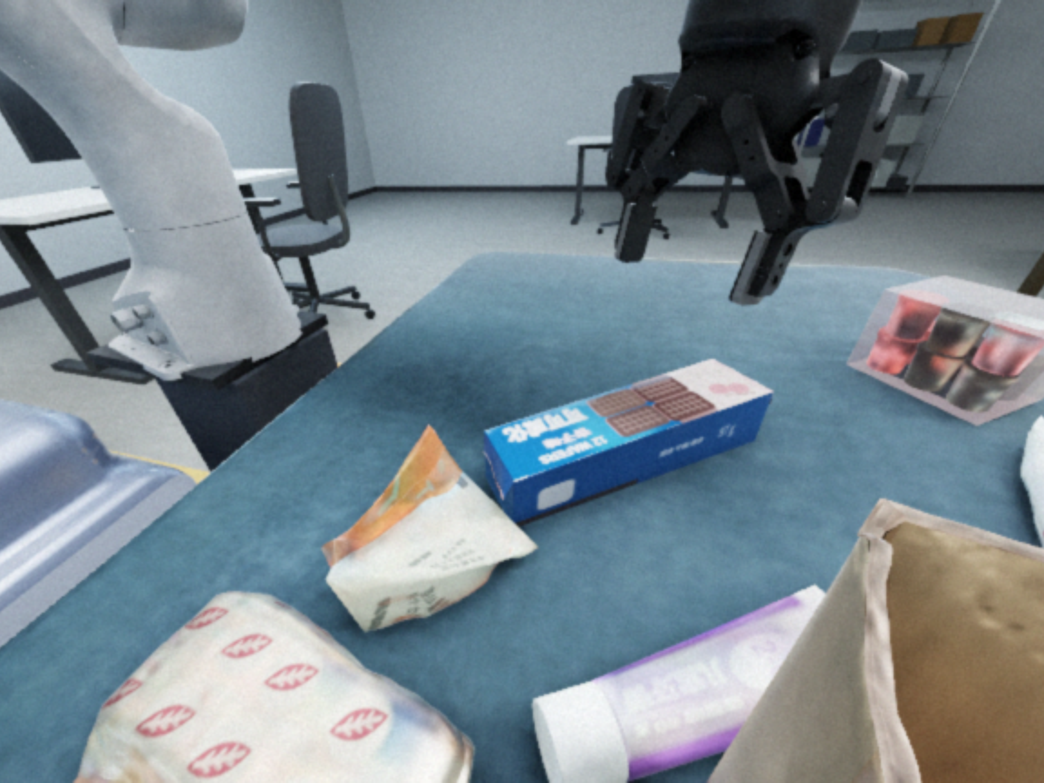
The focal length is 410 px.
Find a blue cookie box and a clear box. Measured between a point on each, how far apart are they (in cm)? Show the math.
Blue cookie box: pixel (655, 441), depth ≈ 27.4 cm
Clear box: pixel (974, 379), depth ≈ 32.5 cm
Gap across the image ≈ 27.3 cm
Depth gap = 32.5 − 27.4 = 5.1 cm
Straight-line distance = √(gap across the image² + depth gap²) = √(27.3² + 5.1²) = 27.8 cm
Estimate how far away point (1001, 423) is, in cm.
33.2
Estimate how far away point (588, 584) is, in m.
0.23
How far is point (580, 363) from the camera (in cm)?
43.7
